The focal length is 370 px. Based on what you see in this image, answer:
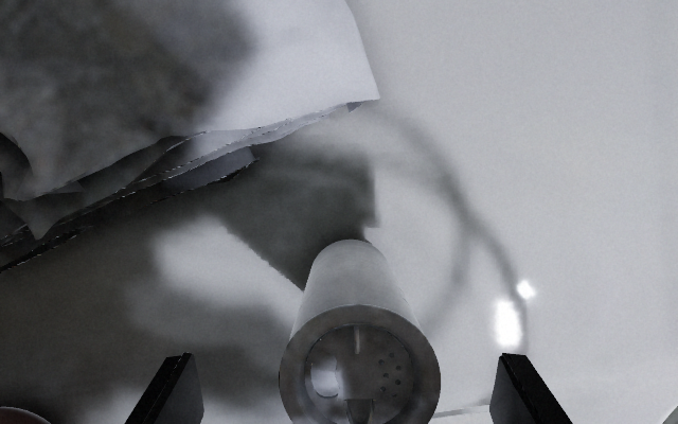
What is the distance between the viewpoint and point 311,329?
92 millimetres

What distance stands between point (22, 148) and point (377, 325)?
0.109 metres

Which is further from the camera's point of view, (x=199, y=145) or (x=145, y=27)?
(x=199, y=145)

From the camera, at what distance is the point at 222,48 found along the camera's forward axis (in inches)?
5.02

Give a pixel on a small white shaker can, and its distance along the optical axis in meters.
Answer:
(361, 346), 0.095 meters

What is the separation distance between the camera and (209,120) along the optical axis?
0.437 feet

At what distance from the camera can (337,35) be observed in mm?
140

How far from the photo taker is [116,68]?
0.121 metres

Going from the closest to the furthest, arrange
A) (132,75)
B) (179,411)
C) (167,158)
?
(179,411), (132,75), (167,158)

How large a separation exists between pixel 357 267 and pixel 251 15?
0.096 meters

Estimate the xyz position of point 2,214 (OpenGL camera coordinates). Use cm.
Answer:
(-11.9, -0.1, -13.0)

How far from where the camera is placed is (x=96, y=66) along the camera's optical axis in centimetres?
11.9

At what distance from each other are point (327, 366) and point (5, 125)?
0.361 ft

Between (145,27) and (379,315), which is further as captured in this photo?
(145,27)

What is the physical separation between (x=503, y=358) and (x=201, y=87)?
4.91 inches

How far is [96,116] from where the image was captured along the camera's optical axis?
4.62 inches

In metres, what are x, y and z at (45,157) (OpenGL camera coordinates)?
(-0.085, 0.016, -0.107)

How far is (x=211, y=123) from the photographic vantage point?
13.5 cm
